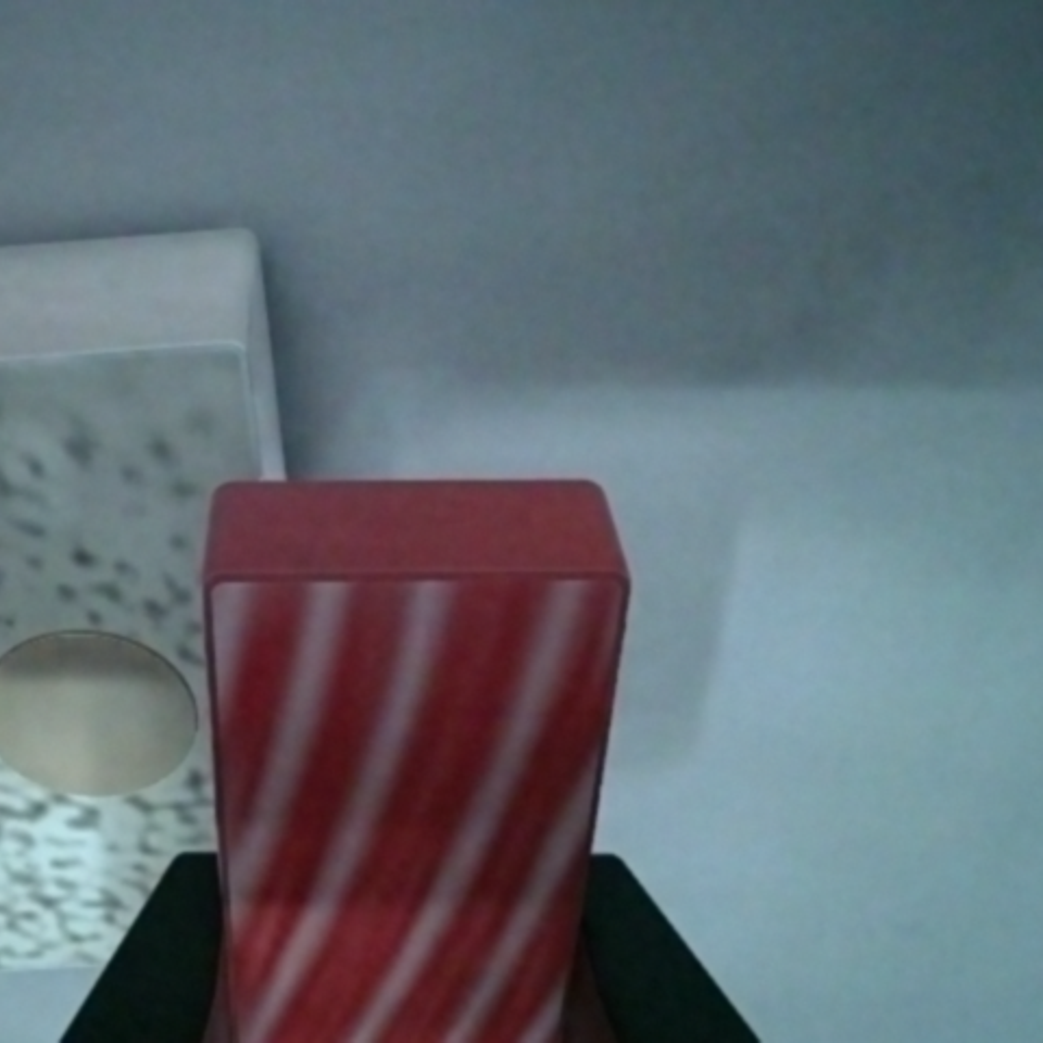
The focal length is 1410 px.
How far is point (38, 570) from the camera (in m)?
0.117
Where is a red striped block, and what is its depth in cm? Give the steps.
Pixel: (381, 696)
Edges: (211, 761), (606, 761)
Size in pixels = 606 - 211 = 395 px
Actual size ~ 2.5 cm
Depth = focal length * actual size / size in pixels = 1410 * 2.5 / 395 = 8.9 cm
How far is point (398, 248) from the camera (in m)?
0.125
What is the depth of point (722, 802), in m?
0.165
